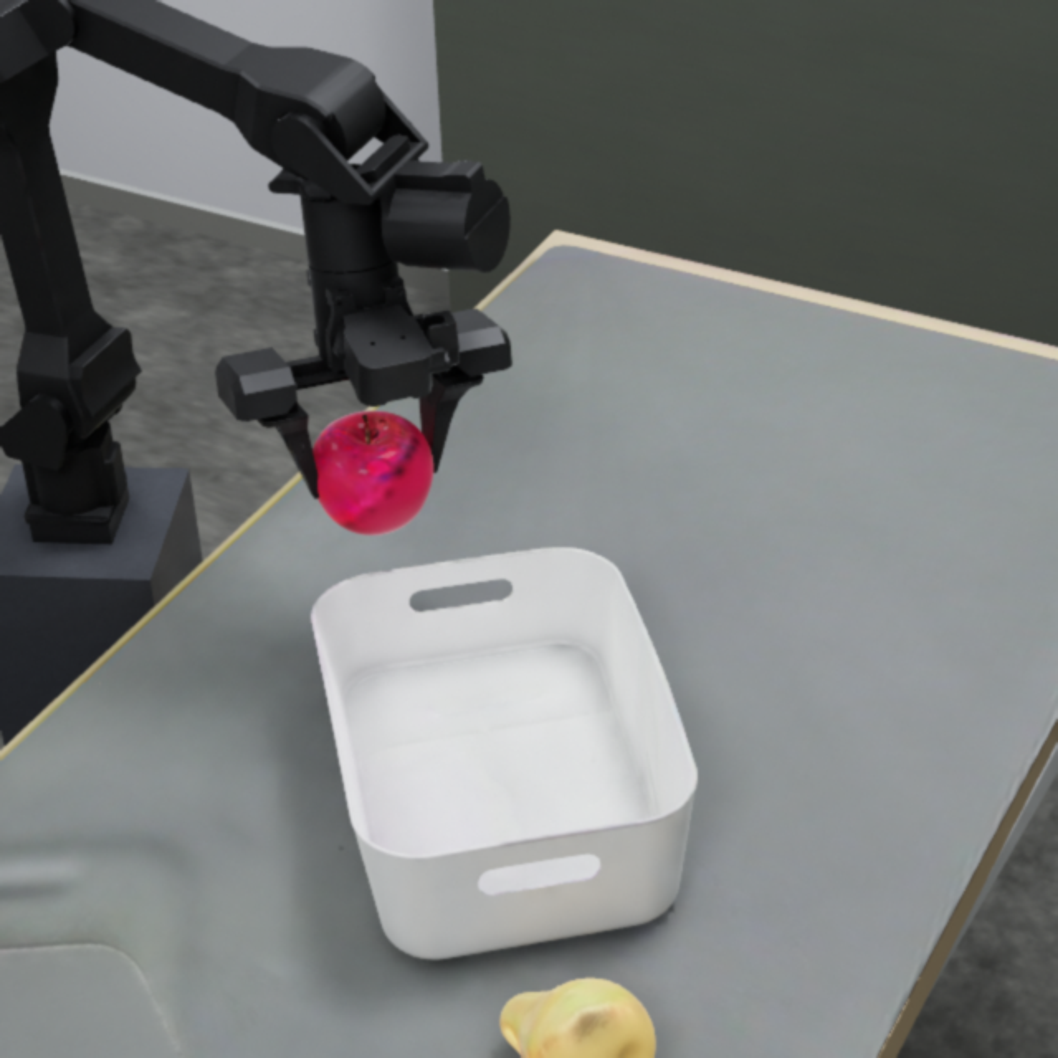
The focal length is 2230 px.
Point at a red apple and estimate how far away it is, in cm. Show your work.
Location: (397, 465)
Endpoints: (367, 411), (383, 533)
Size in pixels = sqrt((383 - 367)^2 + (533 - 411)^2) = 123 px
Actual size: about 8.2 cm
Depth = focal length * actual size / size in pixels = 2230 * 8.2 / 123 = 148.7 cm
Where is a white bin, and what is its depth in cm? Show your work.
Location: (581, 776)
Endpoints: (344, 780), (679, 714)
Size in pixels = sqrt((679 - 344)^2 + (780 - 714)^2) = 341 px
Actual size: about 21.9 cm
Depth = focal length * actual size / size in pixels = 2230 * 21.9 / 341 = 143.2 cm
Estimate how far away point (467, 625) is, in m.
1.540
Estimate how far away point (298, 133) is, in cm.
134.8
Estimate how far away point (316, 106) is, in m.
1.341
